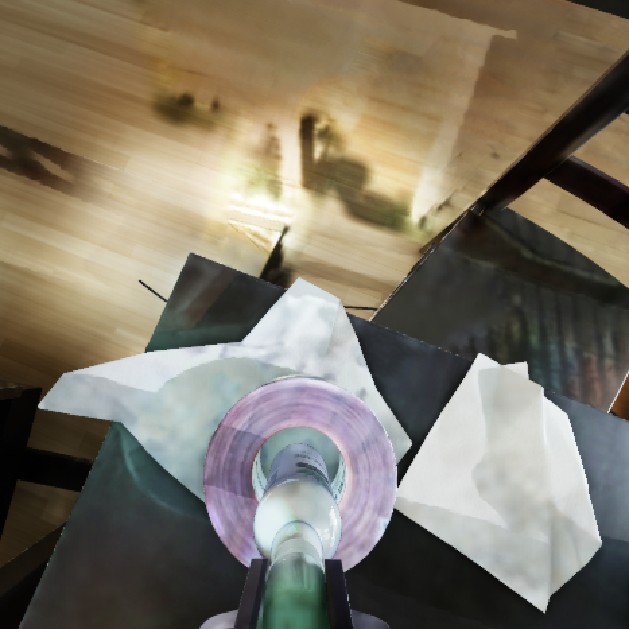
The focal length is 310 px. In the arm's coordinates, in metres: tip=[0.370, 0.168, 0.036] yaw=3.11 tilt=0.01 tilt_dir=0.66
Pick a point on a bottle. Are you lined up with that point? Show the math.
Bottle: at (296, 516)
Going straight down, the gripper lands at: (297, 562)
Offset right in the image ~ 0.000 m
Offset up in the image ~ 0.011 m
Image right, in the arm's axes = (cos(yaw), sin(yaw)) = (cos(3.11), sin(3.11)) = (-1.000, 0.032)
Image up, in the arm's axes = (-sin(yaw), cos(yaw)) = (-0.032, -1.000)
Move = offset right * image right + offset up * image up = 0.000 * (-1.000, 0.032) + 0.011 * (-0.032, -1.000) = (0.000, -0.011) m
Target = tip + move = (0.370, 0.168) + (0.000, -0.011) = (0.370, 0.157) m
Distance to move = sqrt(0.000**2 + (-0.011)**2) = 0.011 m
Lined up (within 0.02 m)? 0.011 < 0.02, so yes
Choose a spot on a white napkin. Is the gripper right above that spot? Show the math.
White napkin: at (482, 505)
Going straight down, the gripper lands at: (297, 562)
Offset right in the image ~ 0.164 m
Offset up in the image ~ -0.038 m (as if seen from straight overhead; perspective puts the point's pixel above the landing spot)
Image right, in the arm's axes = (cos(yaw), sin(yaw)) = (cos(3.11), sin(3.11)) = (-1.000, 0.032)
Image up, in the arm's axes = (-sin(yaw), cos(yaw)) = (-0.032, -1.000)
Move = offset right * image right + offset up * image up = 0.164 * (-1.000, 0.032) + (-0.038) * (-0.032, -1.000) = (-0.163, 0.043) m
Target = tip + move = (0.370, 0.168) + (-0.163, 0.043) = (0.207, 0.211) m
Distance to move = sqrt((-0.163)**2 + 0.043**2) = 0.169 m
Lined up (within 0.02 m)? 0.169 >= 0.02, so no
